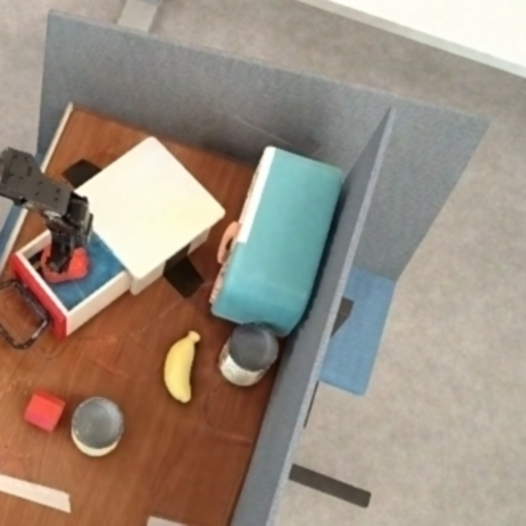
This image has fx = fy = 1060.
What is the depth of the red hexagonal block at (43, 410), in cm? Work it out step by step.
Physical span ≈ 4.2 cm
Edge pixels: (36, 425), (51, 395)
Span in the image = √((51 − 36)² + (425 − 395)²) = 34 px
Depth = focal length × physical span / span in the image = 1060 × 4.2 / 34 = 130.9 cm
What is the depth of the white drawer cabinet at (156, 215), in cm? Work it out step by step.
Physical span ≈ 21.4 cm
Edge pixels: (120, 157), (200, 287)
Span in the image = √((200 − 120)² + (287 − 157)²) = 153 px
Depth = focal length × physical span / span in the image = 1060 × 21.4 / 153 = 148.3 cm
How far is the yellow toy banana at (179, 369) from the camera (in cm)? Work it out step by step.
Physical span ≈ 8.0 cm
Edge pixels: (175, 397), (184, 337)
Span in the image = √((184 − 175)² + (397 − 337)²) = 61 px
Depth = focal length × physical span / span in the image = 1060 × 8.0 / 61 = 139.0 cm
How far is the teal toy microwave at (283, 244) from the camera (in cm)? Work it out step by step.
Physical span ≈ 12.4 cm
Edge pixels: (229, 226), (321, 257)
Span in the image = √((321 − 229)² + (257 − 226)²) = 97 px
Depth = focal length × physical span / span in the image = 1060 × 12.4 / 97 = 135.5 cm
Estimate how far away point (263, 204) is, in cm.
136.3
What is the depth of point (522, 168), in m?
2.332
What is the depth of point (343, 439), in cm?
207.9
